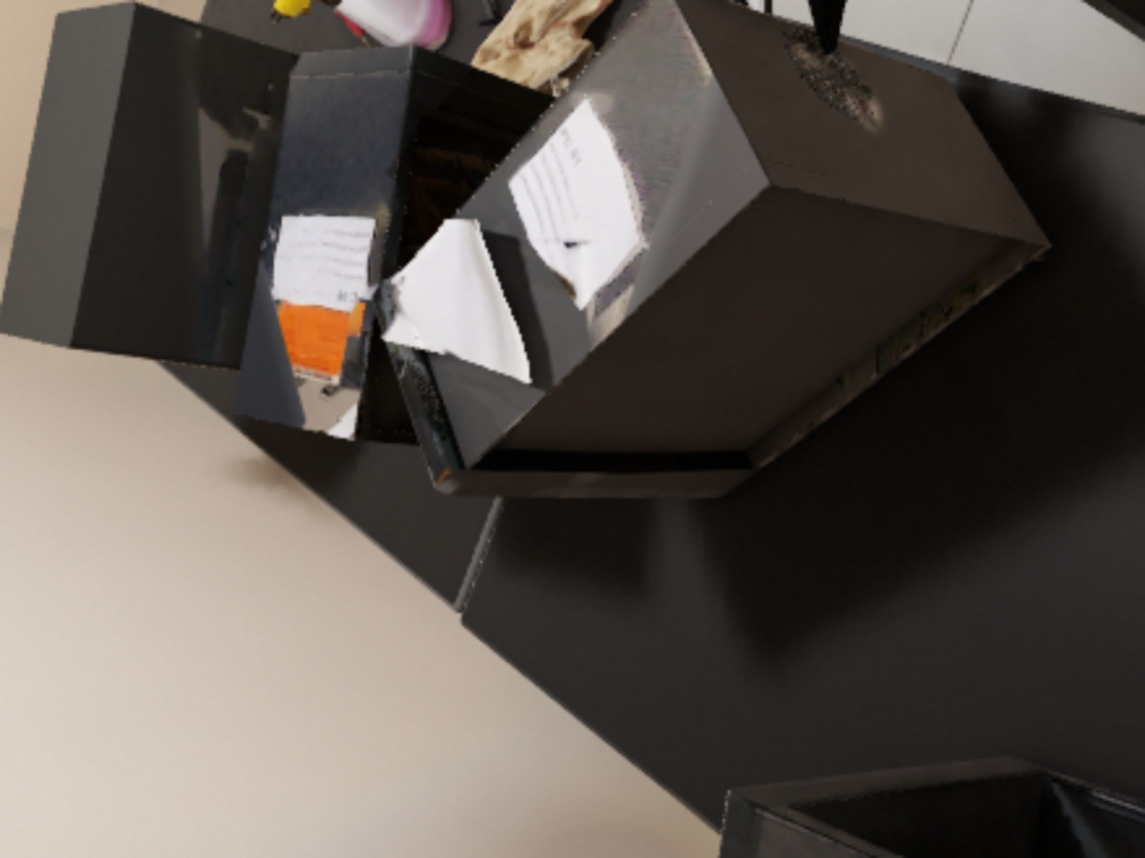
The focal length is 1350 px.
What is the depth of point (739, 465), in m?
1.230
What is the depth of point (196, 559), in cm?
150.0
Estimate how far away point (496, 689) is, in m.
1.430
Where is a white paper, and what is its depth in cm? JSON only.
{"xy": [449, 277], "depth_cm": 102.0}
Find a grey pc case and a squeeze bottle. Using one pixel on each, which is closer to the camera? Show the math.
Grey pc case: at (768, 230), depth ≈ 90.4 cm
Squeeze bottle: at (423, 24), depth ≈ 157.6 cm
Compare the depths: 90.4 < 157.6
Closer: grey pc case
